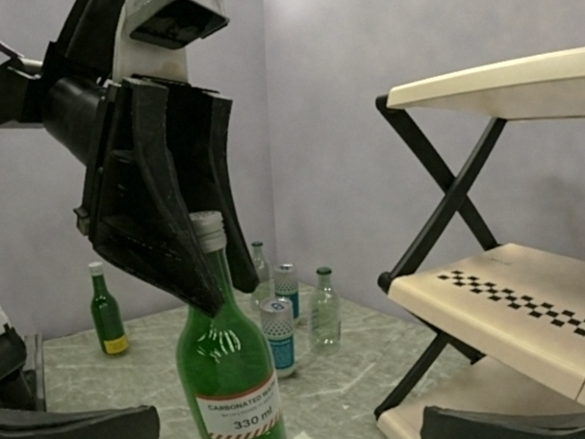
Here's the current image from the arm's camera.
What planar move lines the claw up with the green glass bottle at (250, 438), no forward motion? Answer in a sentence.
The offset is 25 mm left and 103 mm down.
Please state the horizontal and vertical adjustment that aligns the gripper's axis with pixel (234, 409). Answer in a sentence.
To line the gripper up with pixel (234, 409) in its own frame, it should move 33 mm left and 75 mm down.
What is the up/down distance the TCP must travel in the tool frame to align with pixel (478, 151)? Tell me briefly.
Roughly 45 mm up.
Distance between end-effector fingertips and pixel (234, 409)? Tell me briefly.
Close to 102 mm.
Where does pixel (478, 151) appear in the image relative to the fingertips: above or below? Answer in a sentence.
Pixel (478, 151) appears above the fingertips in the image.
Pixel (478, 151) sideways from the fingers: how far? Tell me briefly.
246 mm right to line up with pixel (478, 151).
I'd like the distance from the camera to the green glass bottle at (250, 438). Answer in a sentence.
The depth is 163 mm.
